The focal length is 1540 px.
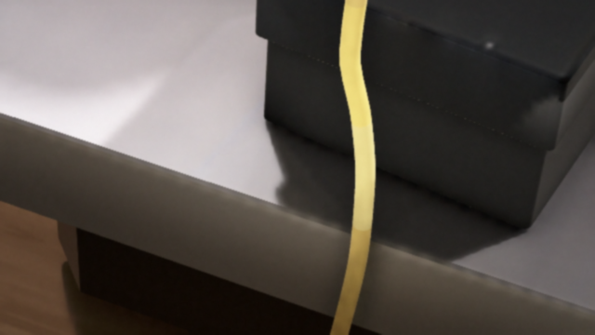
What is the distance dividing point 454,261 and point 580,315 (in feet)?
0.134

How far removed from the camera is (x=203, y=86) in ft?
1.708

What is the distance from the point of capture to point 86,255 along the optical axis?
1.594 m

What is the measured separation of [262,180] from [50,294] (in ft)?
4.030

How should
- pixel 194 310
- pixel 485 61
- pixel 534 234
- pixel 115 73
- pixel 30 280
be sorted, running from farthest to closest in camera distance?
pixel 30 280 → pixel 194 310 → pixel 115 73 → pixel 534 234 → pixel 485 61

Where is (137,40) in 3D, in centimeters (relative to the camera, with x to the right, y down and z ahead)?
(-5.6, -4.4, 53.7)

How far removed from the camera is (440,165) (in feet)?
1.568

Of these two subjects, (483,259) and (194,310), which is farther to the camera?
(194,310)

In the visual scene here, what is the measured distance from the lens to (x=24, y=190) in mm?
521

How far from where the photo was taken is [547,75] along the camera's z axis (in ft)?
1.421

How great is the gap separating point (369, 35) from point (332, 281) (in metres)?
0.082

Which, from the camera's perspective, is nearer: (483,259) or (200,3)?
(483,259)

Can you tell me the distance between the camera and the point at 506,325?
469 mm

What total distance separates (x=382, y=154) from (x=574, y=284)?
74 millimetres

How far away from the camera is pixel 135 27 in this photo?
54.3 centimetres

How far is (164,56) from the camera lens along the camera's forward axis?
0.532 m

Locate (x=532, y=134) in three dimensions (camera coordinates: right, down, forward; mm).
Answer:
(68, -10, 447)
